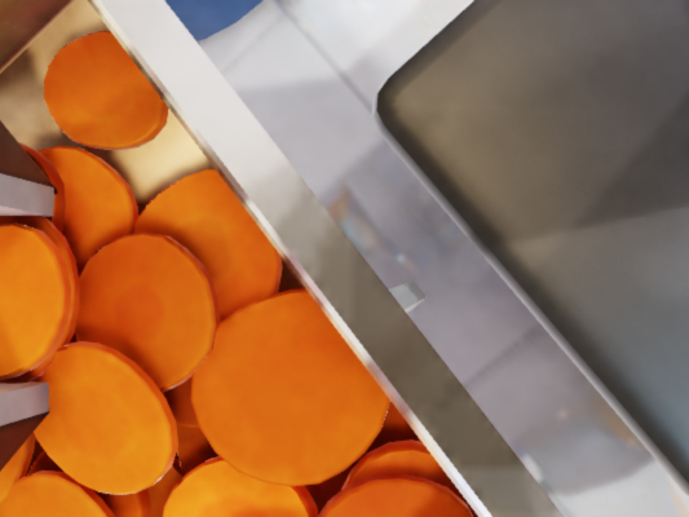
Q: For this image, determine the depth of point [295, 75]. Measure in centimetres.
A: 104.0 centimetres.
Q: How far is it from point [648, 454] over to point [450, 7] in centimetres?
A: 63.1 centimetres.
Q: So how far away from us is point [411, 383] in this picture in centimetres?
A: 12.2 centimetres.
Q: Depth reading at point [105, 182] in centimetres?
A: 16.4 centimetres.
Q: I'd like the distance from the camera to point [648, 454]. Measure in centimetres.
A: 94.6 centimetres.
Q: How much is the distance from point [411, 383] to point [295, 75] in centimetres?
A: 96.1 centimetres.
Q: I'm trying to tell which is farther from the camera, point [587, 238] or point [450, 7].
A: Point [450, 7].
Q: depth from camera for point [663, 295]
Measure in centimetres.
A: 73.0 centimetres.
